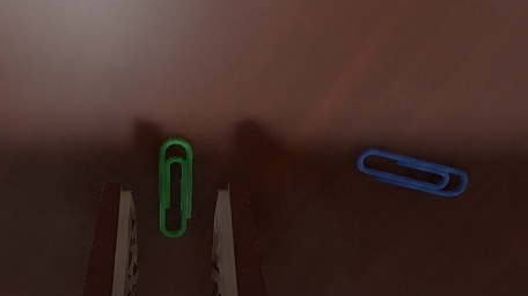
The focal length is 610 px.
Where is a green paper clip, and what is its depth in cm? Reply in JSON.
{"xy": [163, 172], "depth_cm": 14.6}
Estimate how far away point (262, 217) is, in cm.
15.5
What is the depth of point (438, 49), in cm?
13.4
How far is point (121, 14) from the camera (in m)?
0.13
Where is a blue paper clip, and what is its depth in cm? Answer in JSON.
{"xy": [420, 167], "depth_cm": 14.5}
